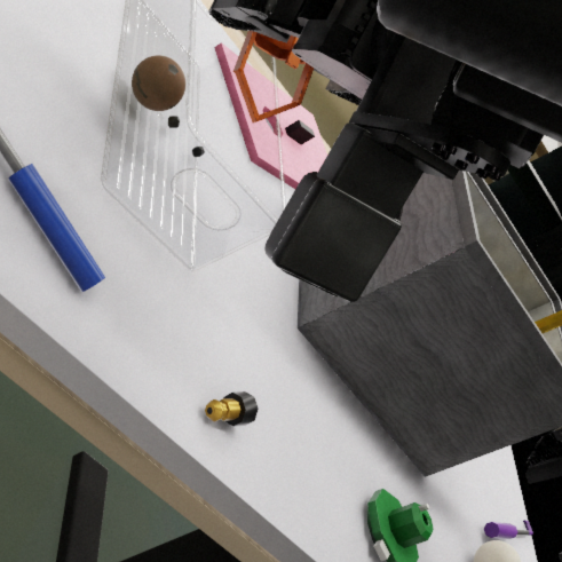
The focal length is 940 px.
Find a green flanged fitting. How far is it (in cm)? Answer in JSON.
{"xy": [387, 523], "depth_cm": 67.5}
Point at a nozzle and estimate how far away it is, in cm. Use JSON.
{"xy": [246, 409], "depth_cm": 55.6}
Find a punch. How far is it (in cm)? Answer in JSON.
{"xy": [58, 230], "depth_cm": 48.6}
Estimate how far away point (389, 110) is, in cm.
42.7
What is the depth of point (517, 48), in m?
0.275
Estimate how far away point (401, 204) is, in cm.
43.2
